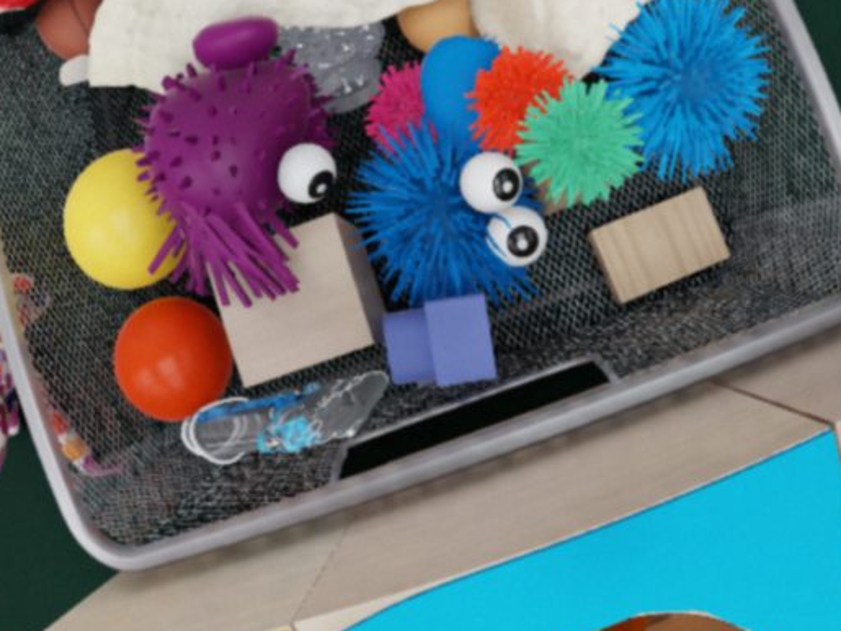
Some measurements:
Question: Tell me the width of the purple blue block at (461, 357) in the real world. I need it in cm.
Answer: 3.6cm, roughly.

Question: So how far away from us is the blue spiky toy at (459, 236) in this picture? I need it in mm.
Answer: I'd estimate 213mm.

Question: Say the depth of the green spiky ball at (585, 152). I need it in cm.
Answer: Maybe 19.0cm.

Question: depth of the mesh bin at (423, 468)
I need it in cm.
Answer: Looks like 19.8cm.

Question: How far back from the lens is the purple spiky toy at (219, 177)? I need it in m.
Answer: Depth: 0.187m.

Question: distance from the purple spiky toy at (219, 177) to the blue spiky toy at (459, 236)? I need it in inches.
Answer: Roughly 3.3in.

